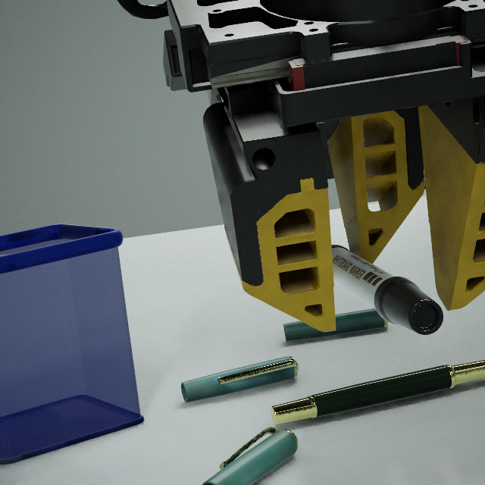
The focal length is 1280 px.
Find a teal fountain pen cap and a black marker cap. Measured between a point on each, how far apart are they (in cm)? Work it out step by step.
Teal fountain pen cap: at (286, 370), depth ≈ 68.1 cm
Black marker cap: at (398, 303), depth ≈ 36.0 cm
Difference in the image plane ≈ 5.5 cm
Depth difference = 68.1 - 36.0 = 32.1 cm
Total distance = √(difference in the image plane² + depth difference²) = √(5.5² + 32.1²) = 32.6 cm
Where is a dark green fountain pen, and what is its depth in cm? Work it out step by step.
Position in the image: (355, 397)
Edge pixels: (376, 379), (381, 403)
Apparent size = √((381 - 376)² + (403 - 379)²) = 25 px
True size ≈ 1.2 cm
Distance from the camera = focal length · true size / apparent size = 1280 · 1.2 / 25 = 61.4 cm
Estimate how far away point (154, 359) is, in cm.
78.0
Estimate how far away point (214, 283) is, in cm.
101.1
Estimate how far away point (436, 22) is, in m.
0.317
